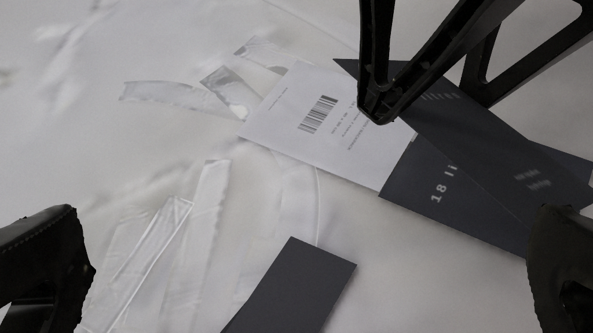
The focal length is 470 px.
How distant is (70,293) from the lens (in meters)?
0.08

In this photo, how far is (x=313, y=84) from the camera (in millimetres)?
313

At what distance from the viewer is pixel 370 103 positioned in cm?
17.6

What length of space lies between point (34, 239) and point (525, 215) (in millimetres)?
131

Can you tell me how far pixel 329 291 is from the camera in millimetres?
230

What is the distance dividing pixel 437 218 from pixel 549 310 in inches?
6.76

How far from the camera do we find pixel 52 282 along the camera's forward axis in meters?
0.08

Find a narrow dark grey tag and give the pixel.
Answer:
[286,289]

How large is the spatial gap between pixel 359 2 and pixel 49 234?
0.12 metres

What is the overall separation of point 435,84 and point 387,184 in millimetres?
70

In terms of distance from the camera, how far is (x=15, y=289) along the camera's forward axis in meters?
0.07

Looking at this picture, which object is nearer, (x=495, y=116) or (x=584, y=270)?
(x=584, y=270)

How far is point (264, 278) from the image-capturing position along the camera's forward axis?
237 mm

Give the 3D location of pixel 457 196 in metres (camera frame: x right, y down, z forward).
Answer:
(0.087, 0.016, 0.255)

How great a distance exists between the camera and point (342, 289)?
230 millimetres

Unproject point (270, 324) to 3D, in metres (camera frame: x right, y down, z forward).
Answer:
(-0.012, 0.075, 0.223)

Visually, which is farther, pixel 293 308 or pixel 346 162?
pixel 346 162
